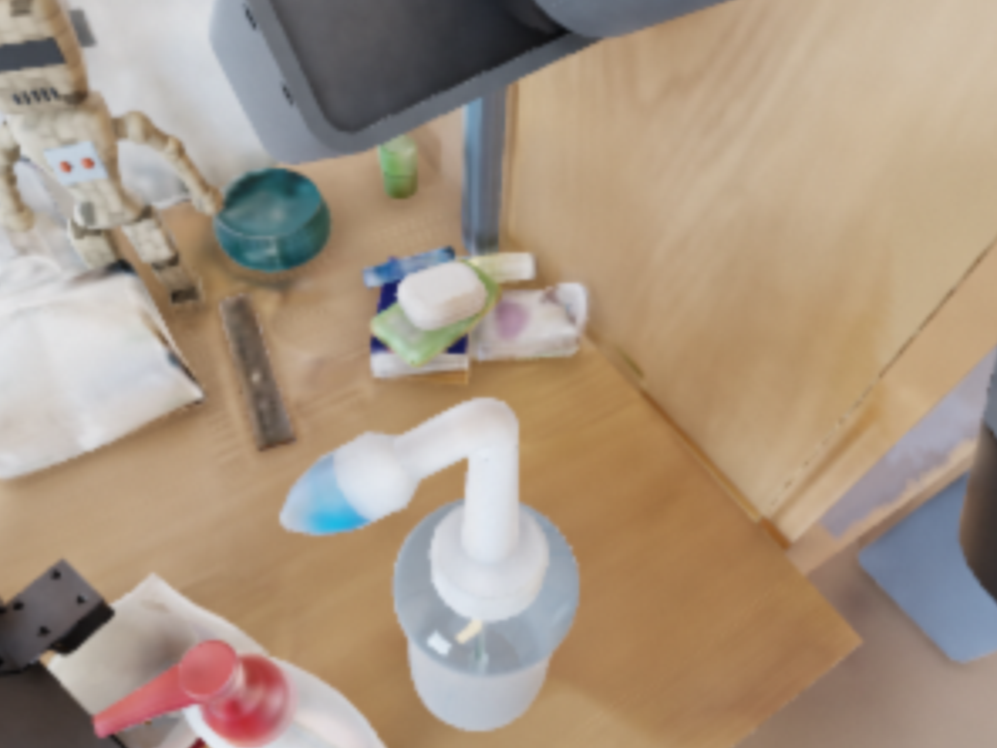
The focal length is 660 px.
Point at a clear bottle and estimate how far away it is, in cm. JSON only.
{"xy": [520, 648], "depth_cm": 22.1}
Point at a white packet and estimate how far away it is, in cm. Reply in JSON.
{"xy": [18, 409], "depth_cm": 38.3}
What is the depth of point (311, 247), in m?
0.507
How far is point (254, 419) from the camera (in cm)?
43.8
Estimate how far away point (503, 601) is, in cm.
20.7
